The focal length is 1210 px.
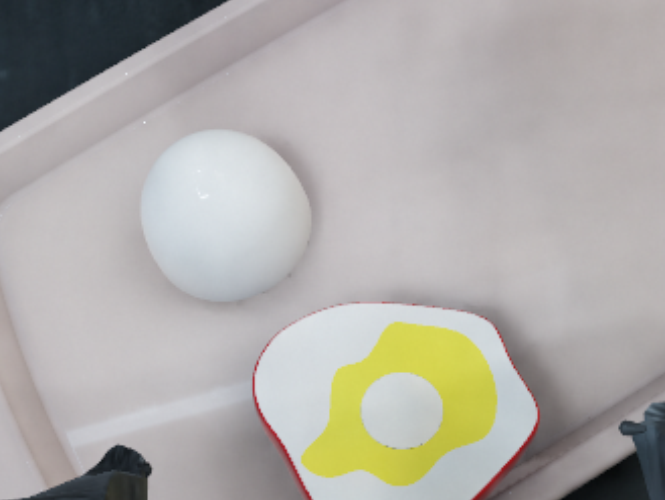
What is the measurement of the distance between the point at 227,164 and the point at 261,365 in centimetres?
4.7

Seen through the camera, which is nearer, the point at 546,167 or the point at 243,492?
the point at 243,492

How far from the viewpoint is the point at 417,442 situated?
0.777 feet

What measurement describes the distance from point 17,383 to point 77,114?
69 mm

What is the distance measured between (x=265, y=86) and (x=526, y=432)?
119mm

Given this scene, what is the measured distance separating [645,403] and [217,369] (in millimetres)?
96

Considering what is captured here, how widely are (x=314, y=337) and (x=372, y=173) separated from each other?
57 millimetres

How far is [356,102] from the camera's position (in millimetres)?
301

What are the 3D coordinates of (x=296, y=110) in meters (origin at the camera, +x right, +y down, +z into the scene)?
(-0.009, -0.035, 0.303)

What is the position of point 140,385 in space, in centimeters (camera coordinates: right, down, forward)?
(-4.4, 3.1, 27.9)

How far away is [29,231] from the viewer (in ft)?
0.991

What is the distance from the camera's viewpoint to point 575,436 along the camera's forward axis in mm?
251

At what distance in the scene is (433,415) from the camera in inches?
9.43

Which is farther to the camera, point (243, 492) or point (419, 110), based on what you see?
point (419, 110)

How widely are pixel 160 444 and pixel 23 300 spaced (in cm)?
5.3

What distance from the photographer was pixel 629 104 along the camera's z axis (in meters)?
0.287

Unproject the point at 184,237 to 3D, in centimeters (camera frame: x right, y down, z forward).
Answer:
(-3.2, -0.3, 26.6)

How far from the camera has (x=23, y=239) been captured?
0.988 feet

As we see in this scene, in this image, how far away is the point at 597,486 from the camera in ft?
0.828

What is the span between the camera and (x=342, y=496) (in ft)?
0.761

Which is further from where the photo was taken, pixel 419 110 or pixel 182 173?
pixel 419 110
